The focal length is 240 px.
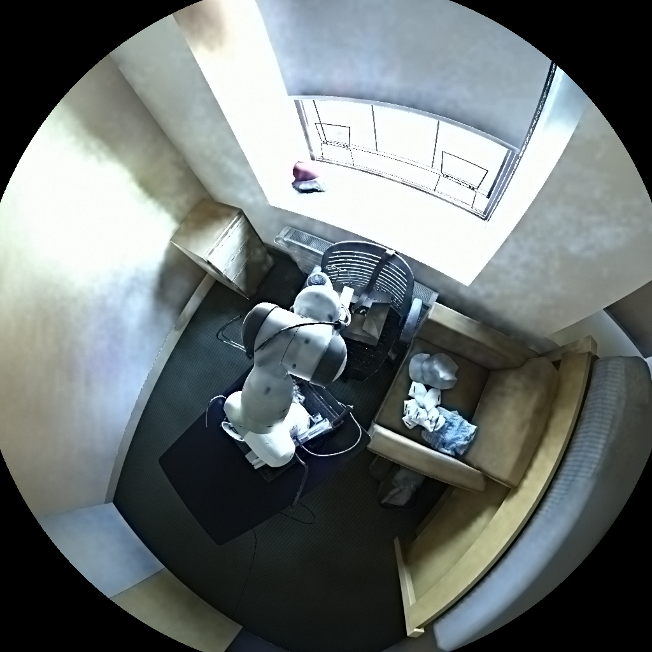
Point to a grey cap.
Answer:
(436, 368)

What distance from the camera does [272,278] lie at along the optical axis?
2.077 m

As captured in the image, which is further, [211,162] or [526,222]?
[211,162]

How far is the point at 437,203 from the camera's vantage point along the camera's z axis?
1150mm

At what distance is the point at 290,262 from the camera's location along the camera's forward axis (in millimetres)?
2094

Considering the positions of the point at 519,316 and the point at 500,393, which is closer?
the point at 519,316

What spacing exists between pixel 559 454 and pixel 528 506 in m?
0.237

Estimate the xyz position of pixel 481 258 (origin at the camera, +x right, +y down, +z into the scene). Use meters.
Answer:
(0.724, -0.314, 0.931)

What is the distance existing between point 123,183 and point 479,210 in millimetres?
2173

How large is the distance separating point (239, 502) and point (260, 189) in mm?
1692

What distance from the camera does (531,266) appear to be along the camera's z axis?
24.86 inches

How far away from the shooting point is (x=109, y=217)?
97.8 centimetres

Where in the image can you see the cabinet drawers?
(244, 255)

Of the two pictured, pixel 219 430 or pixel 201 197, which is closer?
pixel 219 430

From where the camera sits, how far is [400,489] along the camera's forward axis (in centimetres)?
127.4

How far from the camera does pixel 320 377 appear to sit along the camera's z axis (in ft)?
1.398

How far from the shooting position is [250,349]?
43.4 centimetres

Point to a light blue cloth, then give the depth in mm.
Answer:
(457, 440), 1025 mm

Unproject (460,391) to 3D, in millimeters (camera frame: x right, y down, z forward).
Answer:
(746, 363, 1161)

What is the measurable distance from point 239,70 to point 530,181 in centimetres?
125.9
